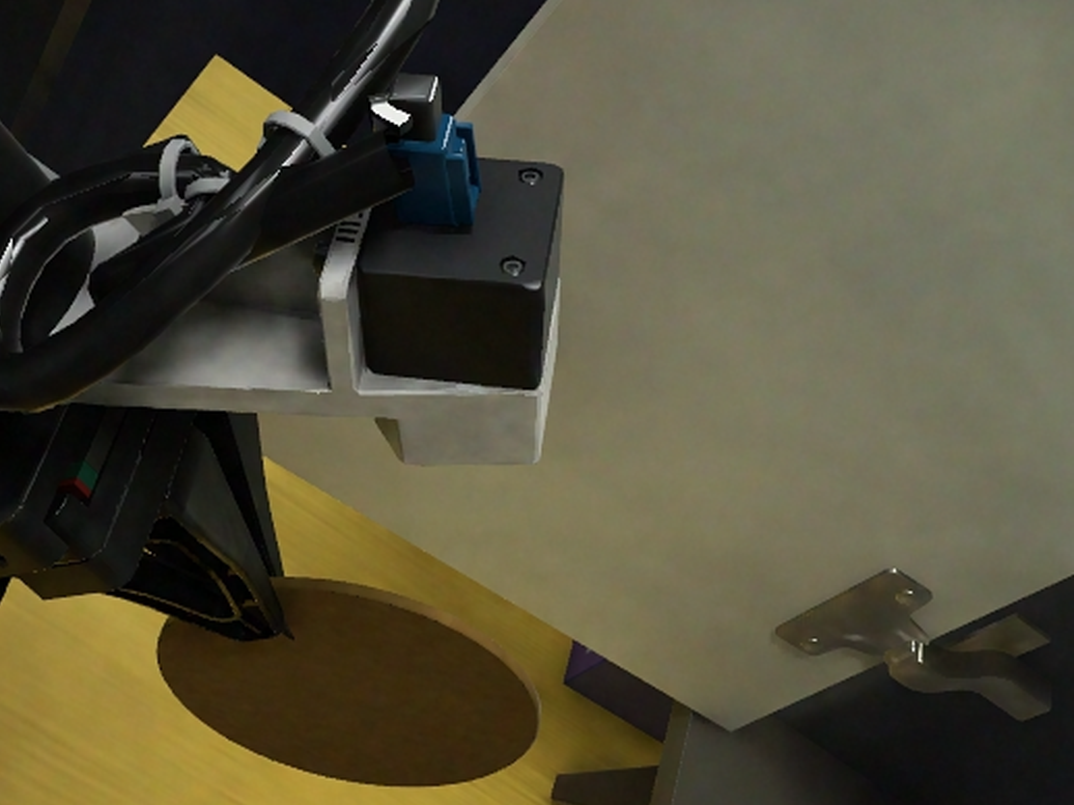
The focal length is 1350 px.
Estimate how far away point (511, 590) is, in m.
0.542
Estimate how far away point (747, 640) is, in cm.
52.3
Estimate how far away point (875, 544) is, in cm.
46.3
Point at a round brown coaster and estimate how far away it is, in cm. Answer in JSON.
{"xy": [401, 685], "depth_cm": 33.2}
